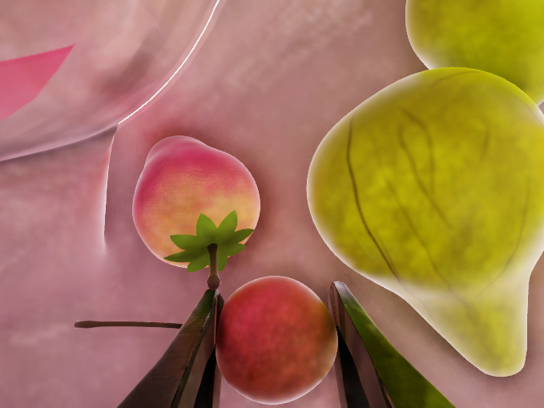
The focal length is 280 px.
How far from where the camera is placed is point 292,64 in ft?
0.450

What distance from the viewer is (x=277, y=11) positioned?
0.405 feet

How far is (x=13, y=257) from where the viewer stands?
0.322 feet

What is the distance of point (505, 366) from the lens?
7.9 centimetres

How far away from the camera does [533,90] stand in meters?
0.080

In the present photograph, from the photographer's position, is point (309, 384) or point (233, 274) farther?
point (233, 274)

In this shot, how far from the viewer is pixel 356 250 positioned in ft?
0.237

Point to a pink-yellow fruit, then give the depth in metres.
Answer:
(181,212), 0.102 metres

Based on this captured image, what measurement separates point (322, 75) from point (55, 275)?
14.5 cm

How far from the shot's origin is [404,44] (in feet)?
0.410

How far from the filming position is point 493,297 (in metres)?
0.066

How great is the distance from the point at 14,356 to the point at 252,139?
0.129 meters

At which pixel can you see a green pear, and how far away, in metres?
(449, 139), 0.053 metres

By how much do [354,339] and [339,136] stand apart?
0.178ft

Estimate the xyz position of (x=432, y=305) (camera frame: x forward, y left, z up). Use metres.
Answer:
(0.075, -0.045, -0.029)

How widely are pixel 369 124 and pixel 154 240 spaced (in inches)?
3.41

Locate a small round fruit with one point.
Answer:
[284,353]

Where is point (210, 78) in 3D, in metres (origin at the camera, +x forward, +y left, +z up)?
(0.130, 0.027, 0.056)

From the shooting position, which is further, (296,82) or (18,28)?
(296,82)

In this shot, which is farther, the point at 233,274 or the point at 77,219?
the point at 233,274
